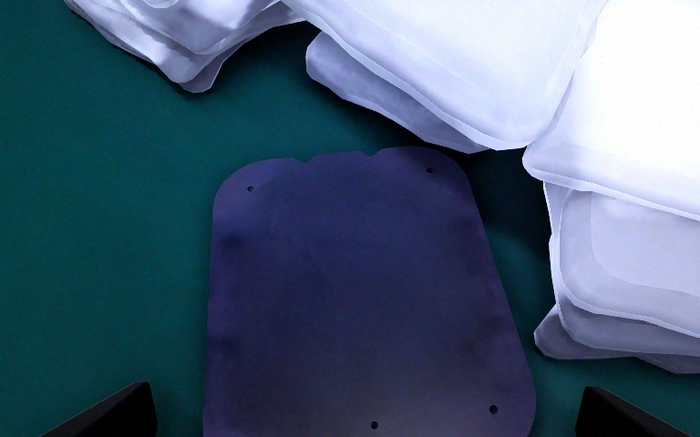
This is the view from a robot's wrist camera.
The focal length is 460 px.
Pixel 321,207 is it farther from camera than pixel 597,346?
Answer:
yes
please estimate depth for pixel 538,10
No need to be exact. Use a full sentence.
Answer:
The camera is separated from pixel 538,10 by 13 cm.
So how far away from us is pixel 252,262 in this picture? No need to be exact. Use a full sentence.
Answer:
The depth of pixel 252,262 is 14 cm.
